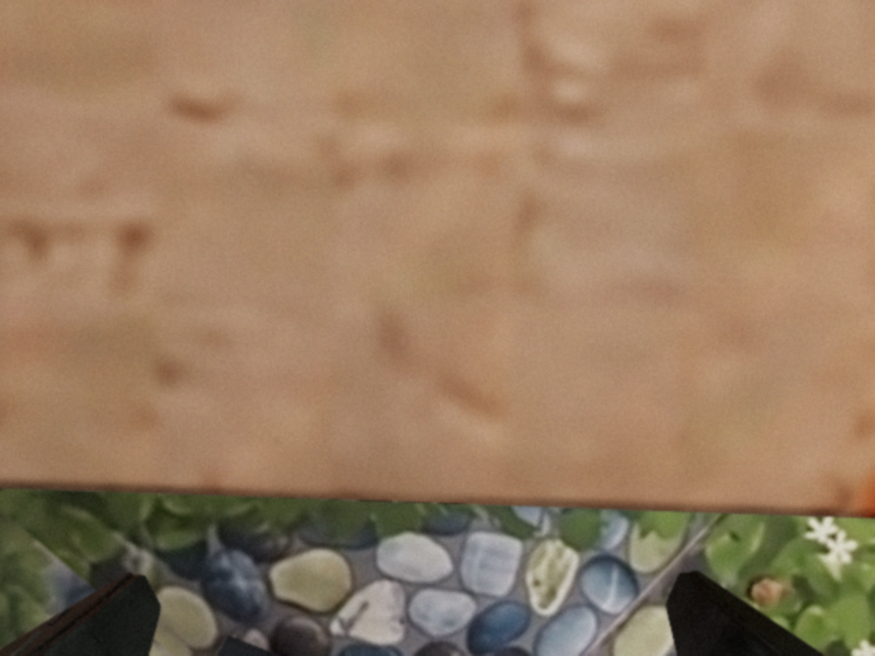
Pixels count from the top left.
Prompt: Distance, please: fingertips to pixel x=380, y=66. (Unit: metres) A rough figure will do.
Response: ~0.08 m

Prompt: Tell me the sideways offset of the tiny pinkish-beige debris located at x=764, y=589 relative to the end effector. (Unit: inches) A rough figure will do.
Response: Right by 8 in

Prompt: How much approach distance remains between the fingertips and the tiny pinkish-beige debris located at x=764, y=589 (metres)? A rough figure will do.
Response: ~0.17 m

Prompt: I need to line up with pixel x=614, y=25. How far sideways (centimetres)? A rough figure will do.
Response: Right by 2 cm

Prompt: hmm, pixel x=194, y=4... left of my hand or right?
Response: Left

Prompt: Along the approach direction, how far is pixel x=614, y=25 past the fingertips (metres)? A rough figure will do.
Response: ~0.01 m

